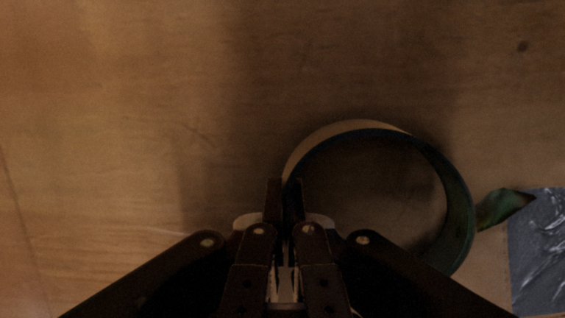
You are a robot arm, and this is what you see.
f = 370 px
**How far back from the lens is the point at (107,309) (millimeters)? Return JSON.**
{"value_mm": 100}

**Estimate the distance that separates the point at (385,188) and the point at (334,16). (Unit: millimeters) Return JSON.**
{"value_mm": 84}

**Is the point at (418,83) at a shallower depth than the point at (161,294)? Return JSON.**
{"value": false}

